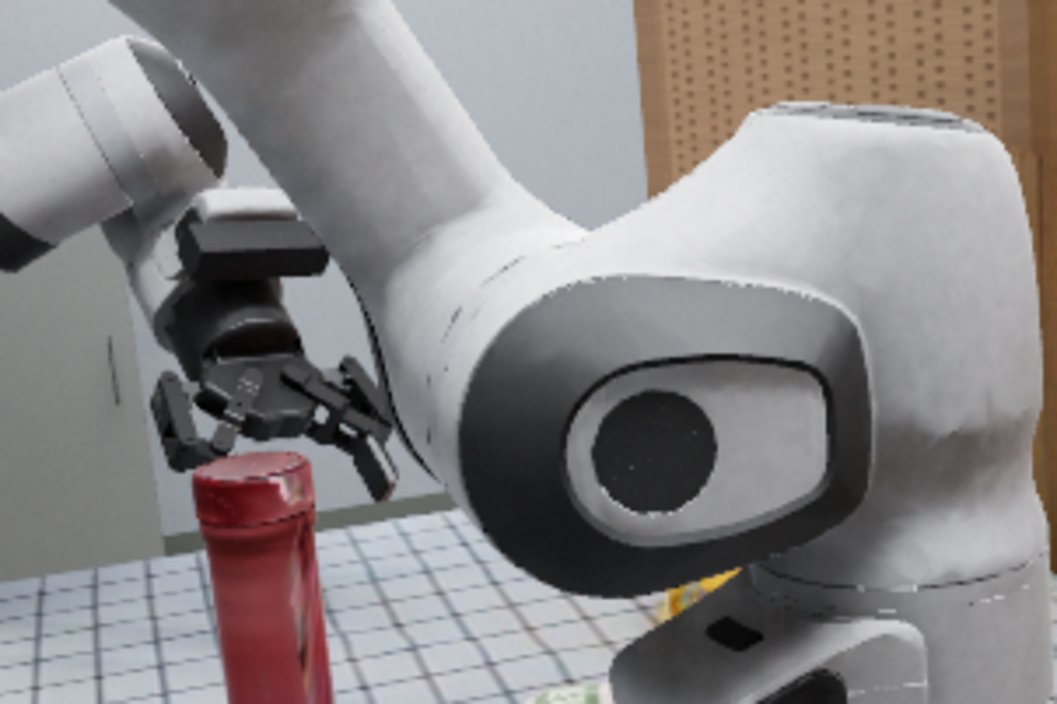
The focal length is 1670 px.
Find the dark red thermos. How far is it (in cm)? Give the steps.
Location: (281, 562)
Opposite edges: (221, 656), (328, 640)
Span in the image = sqrt((328 - 221)^2 + (656 - 640)^2) = 108 px
True span ≈ 5.6 cm
Depth = focal length * true span / span in the image = 1670 * 5.6 / 108 = 86.6 cm
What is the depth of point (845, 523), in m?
0.459
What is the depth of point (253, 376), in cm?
101.0
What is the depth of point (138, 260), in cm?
105.8
